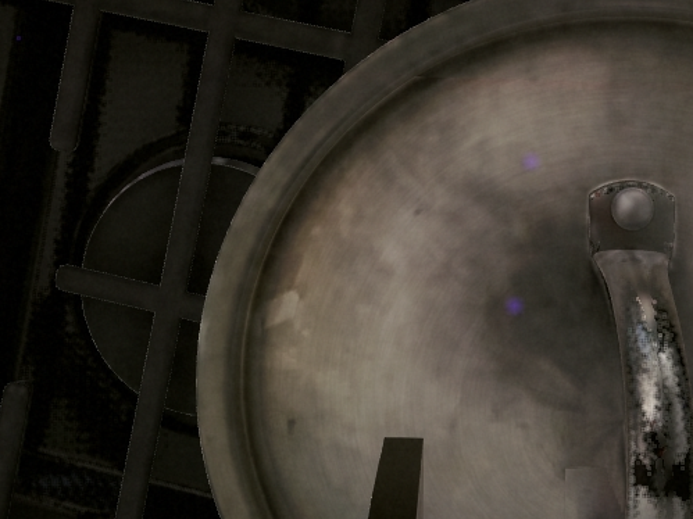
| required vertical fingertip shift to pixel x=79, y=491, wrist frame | 0.108 m down |
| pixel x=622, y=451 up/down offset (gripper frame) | 0.011 m down |
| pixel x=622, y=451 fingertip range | 0.040 m |
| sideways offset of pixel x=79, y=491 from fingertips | 0.189 m left |
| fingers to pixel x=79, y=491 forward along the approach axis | 0.209 m |
